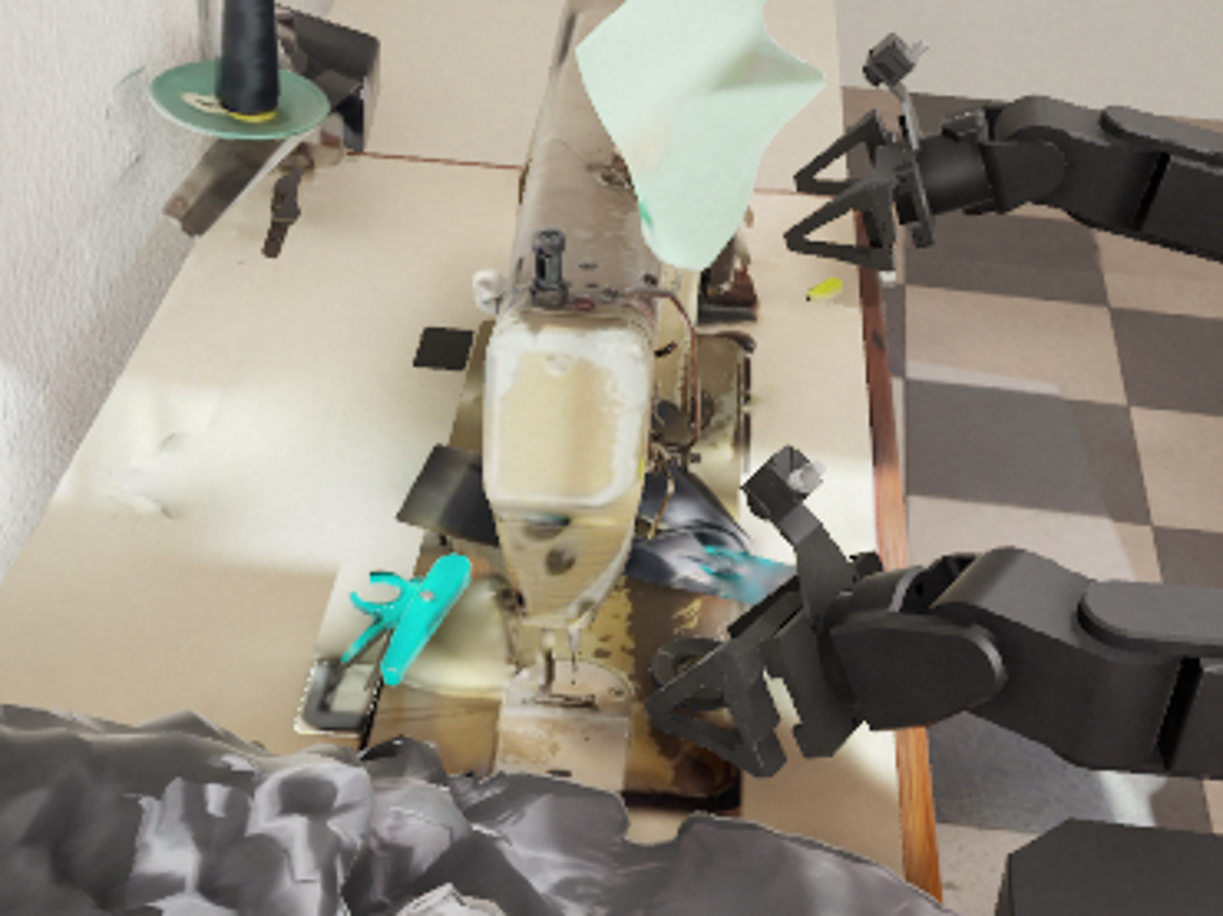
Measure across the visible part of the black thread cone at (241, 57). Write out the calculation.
Physical size ≈ 4.2 cm
Endpoints: (214, 57), (277, 57)
Apparent size = 277 − 214 = 63 px
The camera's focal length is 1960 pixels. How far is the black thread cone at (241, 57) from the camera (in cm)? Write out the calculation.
Depth = focal length × physical size ÷ apparent size = 1960 × 4.2 ÷ 63 = 130.7 cm
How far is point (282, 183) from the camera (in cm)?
140.8
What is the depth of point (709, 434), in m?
1.235
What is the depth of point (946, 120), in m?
1.394
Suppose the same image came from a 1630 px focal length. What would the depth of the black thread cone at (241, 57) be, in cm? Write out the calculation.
Depth = focal length × physical size ÷ apparent size = 1630 × 4.2 ÷ 63 = 108.7 cm
